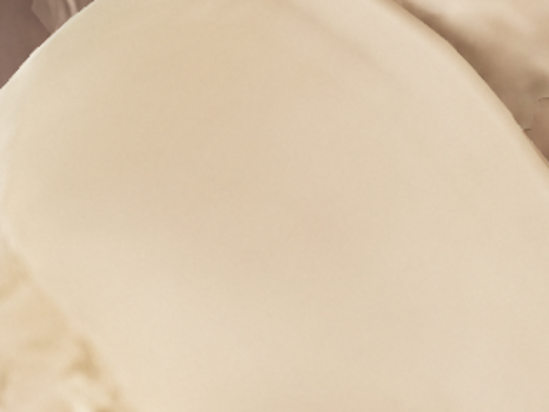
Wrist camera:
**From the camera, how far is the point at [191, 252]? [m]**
0.284 meters

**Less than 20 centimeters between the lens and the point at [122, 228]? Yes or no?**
No

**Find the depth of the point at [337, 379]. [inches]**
11.0 inches

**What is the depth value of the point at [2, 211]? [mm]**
302 millimeters

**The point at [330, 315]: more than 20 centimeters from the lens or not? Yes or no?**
Yes

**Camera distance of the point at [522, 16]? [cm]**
27.4 centimeters

